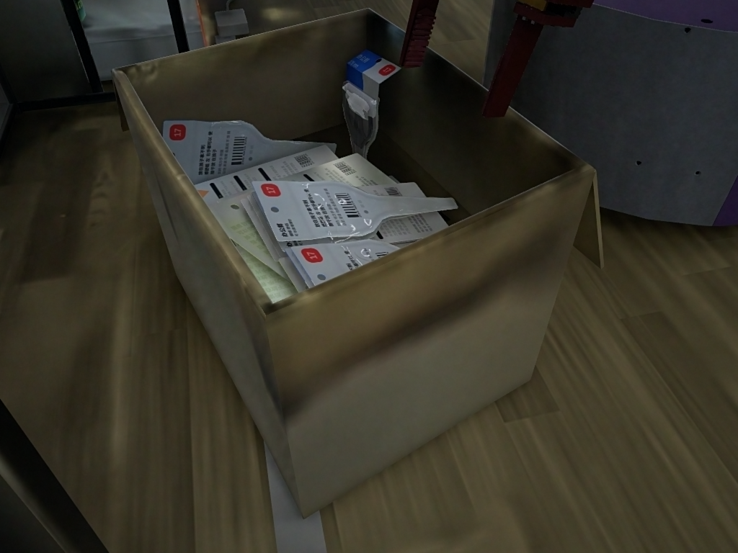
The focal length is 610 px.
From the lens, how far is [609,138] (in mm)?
764

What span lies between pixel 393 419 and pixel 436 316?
12.4 cm

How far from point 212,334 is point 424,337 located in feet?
0.98

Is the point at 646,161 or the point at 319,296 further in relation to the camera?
the point at 646,161

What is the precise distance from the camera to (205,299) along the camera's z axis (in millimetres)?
606

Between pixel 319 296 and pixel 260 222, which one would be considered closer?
pixel 319 296

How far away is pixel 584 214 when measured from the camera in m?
0.56

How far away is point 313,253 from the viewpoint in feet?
1.82

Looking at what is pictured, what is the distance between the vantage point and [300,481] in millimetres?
522

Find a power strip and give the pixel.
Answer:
(233, 24)

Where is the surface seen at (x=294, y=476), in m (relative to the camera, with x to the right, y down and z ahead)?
(-0.063, 0.169, 0.516)

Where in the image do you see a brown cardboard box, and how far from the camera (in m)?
(433, 358), 0.524 m

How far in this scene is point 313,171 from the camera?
0.71m

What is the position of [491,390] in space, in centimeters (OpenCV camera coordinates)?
(13.0, 12.1, 64.5)

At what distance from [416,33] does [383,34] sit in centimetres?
21.7

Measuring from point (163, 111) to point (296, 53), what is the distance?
0.16 meters

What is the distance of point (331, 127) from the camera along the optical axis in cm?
79.3

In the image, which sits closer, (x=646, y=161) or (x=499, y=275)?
(x=499, y=275)

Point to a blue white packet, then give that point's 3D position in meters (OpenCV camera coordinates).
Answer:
(363, 68), at (-0.006, -0.245, 0.718)

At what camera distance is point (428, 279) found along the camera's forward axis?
443 mm
